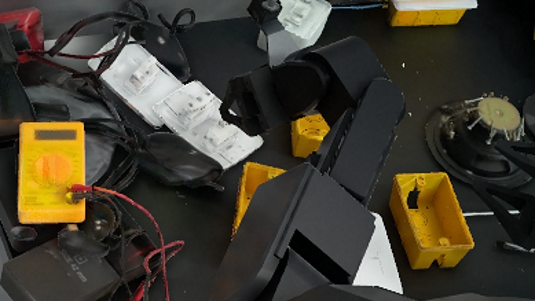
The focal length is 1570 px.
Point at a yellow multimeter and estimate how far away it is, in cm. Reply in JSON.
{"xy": [52, 149], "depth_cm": 169.2}
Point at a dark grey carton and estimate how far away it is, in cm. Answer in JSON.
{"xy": [54, 281], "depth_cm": 164.9}
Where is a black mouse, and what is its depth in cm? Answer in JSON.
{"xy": [180, 161], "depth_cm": 179.4}
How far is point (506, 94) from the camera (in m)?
2.018
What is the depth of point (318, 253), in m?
1.472
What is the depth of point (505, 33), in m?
2.089
